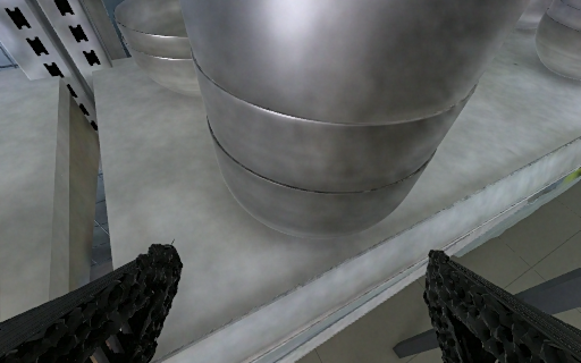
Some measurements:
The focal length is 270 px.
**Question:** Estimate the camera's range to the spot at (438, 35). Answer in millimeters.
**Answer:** 67mm

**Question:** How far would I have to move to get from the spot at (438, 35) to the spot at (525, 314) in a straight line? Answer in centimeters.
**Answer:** 7cm

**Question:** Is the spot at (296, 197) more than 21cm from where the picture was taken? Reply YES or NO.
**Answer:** NO

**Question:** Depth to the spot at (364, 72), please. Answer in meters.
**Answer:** 0.07m

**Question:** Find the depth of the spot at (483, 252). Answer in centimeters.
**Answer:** 143cm

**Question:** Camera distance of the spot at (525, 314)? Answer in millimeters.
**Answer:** 58mm

